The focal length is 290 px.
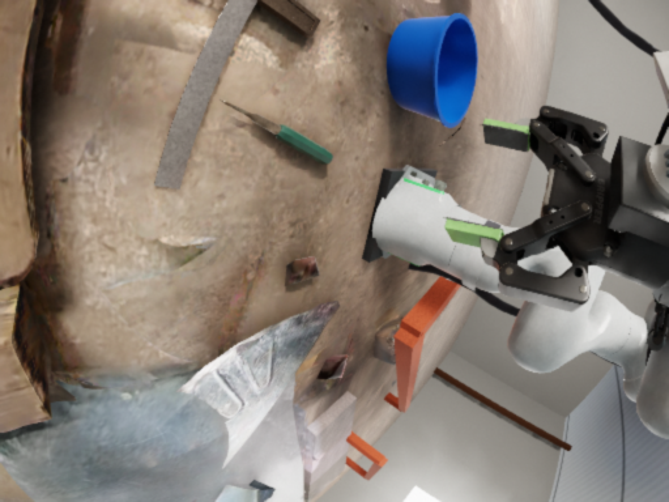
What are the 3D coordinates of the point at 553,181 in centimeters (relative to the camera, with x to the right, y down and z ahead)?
(14.5, -4.6, 15.0)

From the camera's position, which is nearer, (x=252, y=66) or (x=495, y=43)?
(x=252, y=66)

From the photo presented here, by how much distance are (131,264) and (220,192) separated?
108mm

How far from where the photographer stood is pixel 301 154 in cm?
31.4

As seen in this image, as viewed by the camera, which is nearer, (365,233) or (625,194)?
(625,194)

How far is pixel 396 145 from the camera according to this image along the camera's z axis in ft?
1.496

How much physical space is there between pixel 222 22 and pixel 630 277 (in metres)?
0.349

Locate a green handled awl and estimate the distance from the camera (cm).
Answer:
(288, 133), 26.6 cm

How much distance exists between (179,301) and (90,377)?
0.138 m

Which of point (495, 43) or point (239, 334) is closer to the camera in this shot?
point (239, 334)

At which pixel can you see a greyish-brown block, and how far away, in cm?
(340, 411), 80.5 cm

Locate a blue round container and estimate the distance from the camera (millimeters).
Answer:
(443, 72), 422 millimeters

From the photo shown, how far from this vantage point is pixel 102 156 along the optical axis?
15.9cm

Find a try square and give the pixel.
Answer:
[209, 58]

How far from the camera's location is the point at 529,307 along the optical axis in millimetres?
357

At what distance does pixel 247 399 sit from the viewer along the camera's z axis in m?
0.415

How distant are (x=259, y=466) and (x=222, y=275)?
2.079ft

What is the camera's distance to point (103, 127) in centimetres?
15.0

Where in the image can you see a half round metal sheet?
(246, 399)

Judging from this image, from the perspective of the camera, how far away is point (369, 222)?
1.626 ft

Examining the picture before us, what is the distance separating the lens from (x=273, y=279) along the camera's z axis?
37.1cm

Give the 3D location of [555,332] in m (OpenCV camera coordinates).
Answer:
(0.311, 0.115, 0.311)
